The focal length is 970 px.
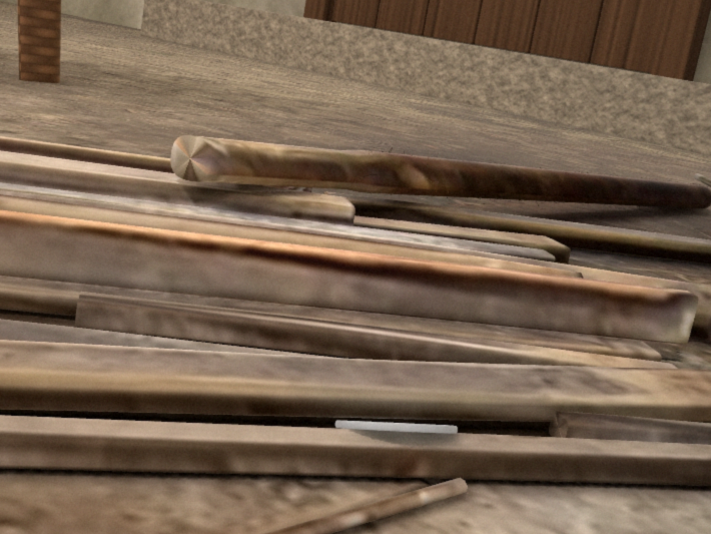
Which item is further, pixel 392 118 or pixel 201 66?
pixel 201 66

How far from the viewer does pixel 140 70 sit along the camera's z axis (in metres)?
1.196

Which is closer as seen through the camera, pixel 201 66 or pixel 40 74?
pixel 40 74

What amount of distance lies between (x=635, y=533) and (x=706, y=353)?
0.514 ft

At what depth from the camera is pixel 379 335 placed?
25.3cm

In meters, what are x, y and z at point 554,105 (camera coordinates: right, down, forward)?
(0.354, -0.287, 1.727)

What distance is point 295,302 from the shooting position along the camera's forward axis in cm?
26.8

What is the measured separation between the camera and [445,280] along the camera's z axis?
0.908 ft

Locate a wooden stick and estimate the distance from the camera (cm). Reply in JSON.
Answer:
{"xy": [393, 173], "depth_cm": 41.7}

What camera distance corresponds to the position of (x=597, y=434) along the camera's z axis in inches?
8.60

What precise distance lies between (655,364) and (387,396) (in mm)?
100

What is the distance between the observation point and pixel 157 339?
0.735 ft

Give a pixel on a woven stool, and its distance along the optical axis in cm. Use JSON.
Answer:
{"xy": [31, 44], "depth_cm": 81.4}

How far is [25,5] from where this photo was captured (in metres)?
0.803

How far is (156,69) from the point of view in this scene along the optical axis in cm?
126.8

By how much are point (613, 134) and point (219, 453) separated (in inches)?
62.21

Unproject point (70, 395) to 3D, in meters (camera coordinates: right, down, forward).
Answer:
(-0.054, 0.024, 0.185)

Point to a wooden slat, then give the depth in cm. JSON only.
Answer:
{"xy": [83, 442], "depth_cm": 16.6}

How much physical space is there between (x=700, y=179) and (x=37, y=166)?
15.34 inches

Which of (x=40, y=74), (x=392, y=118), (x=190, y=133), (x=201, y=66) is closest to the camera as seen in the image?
(x=190, y=133)
